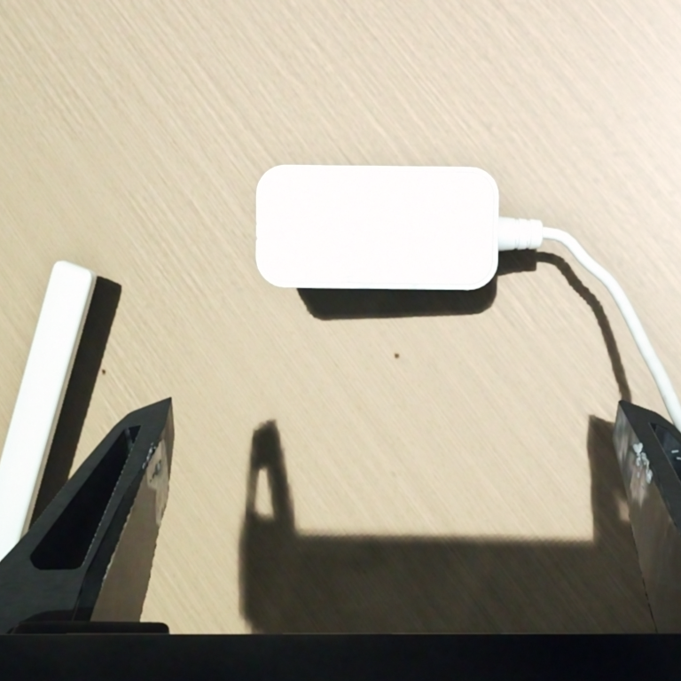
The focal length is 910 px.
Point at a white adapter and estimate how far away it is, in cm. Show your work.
Pixel: (362, 202)
Edge pixels: (256, 225), (542, 229)
Size in pixels = √((542 − 256)² + (229 − 225)²) = 286 px
Real size ≈ 6.6 cm
Distance = focal length × real size / size in pixels = 910 × 6.6 / 286 = 21.0 cm
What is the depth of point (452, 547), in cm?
25.9
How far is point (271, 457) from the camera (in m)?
0.278
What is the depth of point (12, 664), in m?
0.098
